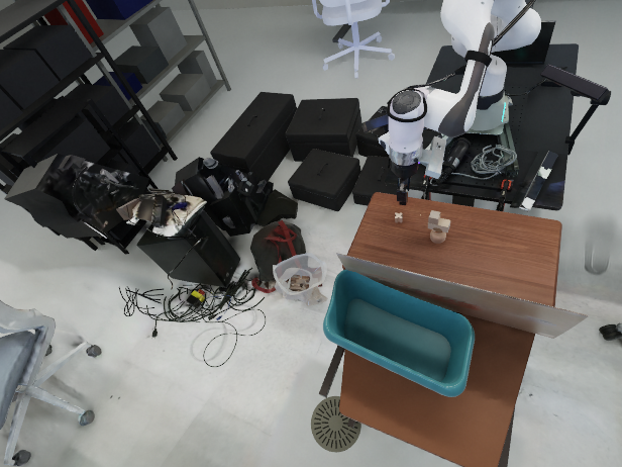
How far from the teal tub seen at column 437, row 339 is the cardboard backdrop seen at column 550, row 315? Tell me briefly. The distance is about 33.7 centimetres.
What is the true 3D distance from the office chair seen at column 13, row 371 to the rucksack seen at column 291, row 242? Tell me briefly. Close to 140.9 centimetres.
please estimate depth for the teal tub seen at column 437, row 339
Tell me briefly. Maybe 115.3 centimetres.
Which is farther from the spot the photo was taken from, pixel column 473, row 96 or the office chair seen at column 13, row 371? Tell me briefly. The office chair seen at column 13, row 371, by depth.
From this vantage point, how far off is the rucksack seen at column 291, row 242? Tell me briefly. Looks like 213.6 centimetres.
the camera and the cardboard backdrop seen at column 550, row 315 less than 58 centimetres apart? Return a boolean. False
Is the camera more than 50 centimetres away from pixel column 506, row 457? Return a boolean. True
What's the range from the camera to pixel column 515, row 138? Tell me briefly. 143.8 centimetres.
